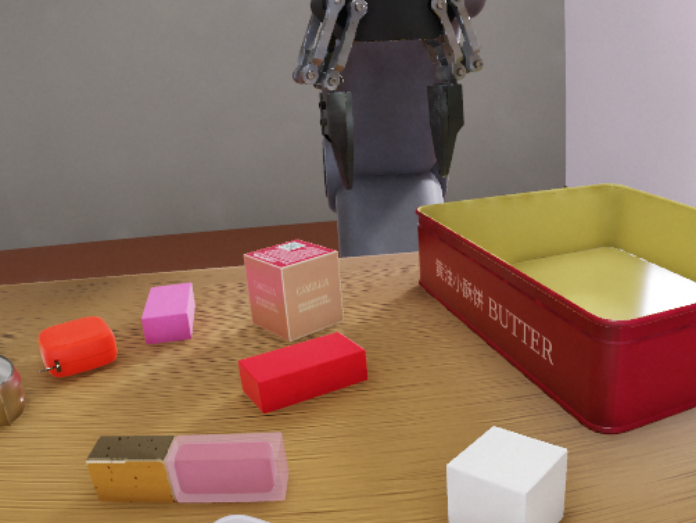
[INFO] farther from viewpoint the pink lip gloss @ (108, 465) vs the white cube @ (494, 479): The pink lip gloss
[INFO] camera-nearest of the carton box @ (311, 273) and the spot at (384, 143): The carton box @ (311, 273)
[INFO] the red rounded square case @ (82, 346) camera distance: 0.372 meters
